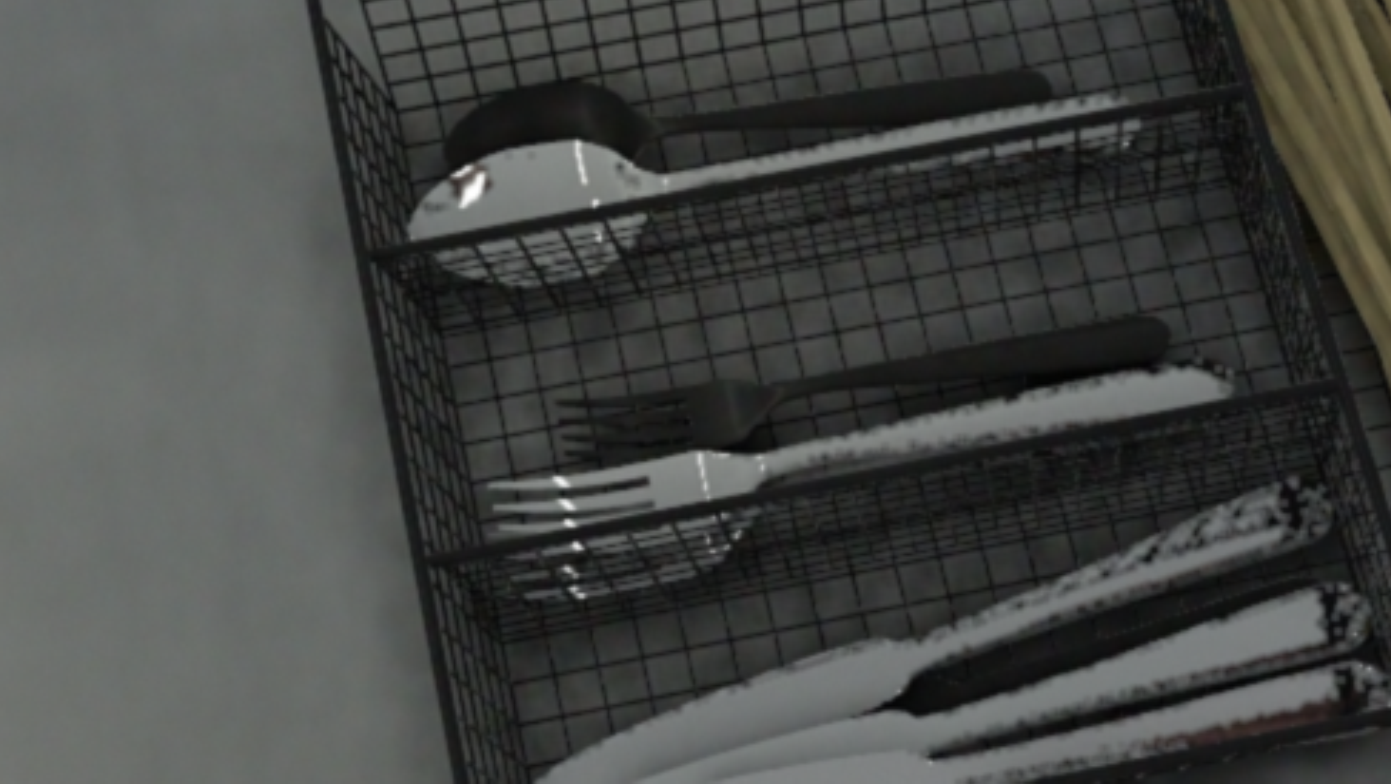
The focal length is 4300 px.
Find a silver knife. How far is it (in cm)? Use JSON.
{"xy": [1341, 625], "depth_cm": 105.0}
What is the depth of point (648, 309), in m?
1.115
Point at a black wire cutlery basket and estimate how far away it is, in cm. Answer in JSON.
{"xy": [383, 258], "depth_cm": 106.5}
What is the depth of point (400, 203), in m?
1.131
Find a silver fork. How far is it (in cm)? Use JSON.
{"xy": [685, 468], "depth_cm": 107.7}
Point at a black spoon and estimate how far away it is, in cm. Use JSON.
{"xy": [631, 132], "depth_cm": 112.7}
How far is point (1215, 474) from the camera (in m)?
1.068
